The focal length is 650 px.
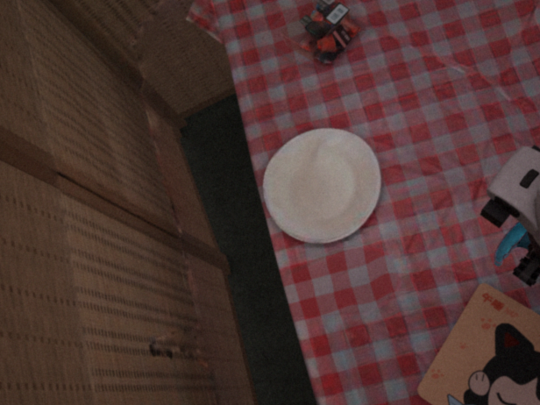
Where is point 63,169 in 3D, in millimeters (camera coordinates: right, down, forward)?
(-344, -55, 1078)

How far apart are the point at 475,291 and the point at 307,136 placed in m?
0.384

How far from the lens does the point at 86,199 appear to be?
44.12 inches

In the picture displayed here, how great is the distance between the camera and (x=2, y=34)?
1077mm

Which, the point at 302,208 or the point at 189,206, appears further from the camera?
the point at 189,206

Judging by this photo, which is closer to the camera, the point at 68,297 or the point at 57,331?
the point at 57,331

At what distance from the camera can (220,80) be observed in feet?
6.320

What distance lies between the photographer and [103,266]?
1.101 m

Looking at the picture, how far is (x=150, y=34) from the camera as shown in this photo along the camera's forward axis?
1.633 m

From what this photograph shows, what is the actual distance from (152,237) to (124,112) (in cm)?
36.0

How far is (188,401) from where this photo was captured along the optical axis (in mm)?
1267

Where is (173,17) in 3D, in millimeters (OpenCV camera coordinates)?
(-241, -461, 1610)

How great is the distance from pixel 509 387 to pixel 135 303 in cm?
64.7

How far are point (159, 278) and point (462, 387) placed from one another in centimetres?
64.6

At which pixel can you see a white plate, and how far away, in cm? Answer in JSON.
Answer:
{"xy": [311, 171], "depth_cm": 113.4}

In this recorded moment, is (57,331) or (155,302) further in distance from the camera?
(155,302)

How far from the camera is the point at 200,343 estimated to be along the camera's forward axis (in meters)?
1.447

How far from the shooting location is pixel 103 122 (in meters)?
1.378
